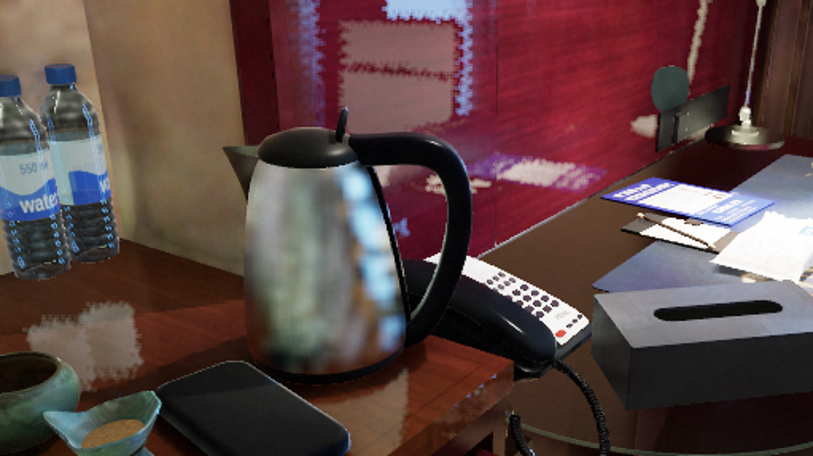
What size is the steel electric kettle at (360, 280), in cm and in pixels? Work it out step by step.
True span ≈ 23.1 cm
Endpoints: (340, 116), (372, 374)
Span in pixels = √((372 − 340)² + (374 − 116)²) = 260 px
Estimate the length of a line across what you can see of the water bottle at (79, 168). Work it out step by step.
True span ≈ 20.8 cm
Endpoints: (62, 84), (99, 261)
Span in pixels = √((99 − 62)² + (261 − 84)²) = 181 px
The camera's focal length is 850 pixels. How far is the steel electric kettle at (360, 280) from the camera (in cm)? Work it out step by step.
Depth = focal length × true span / span in pixels = 850 × 23.1 / 260 = 75.5 cm
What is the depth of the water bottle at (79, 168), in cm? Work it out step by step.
Depth = focal length × true span / span in pixels = 850 × 20.8 / 181 = 97.7 cm
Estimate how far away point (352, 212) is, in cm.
72.1
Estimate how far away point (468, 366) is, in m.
0.797
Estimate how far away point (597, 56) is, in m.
1.454
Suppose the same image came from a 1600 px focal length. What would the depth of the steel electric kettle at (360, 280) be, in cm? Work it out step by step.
Depth = focal length × true span / span in pixels = 1600 × 23.1 / 260 = 142.2 cm
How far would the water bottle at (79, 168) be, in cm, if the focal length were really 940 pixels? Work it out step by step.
Depth = focal length × true span / span in pixels = 940 × 20.8 / 181 = 108.0 cm
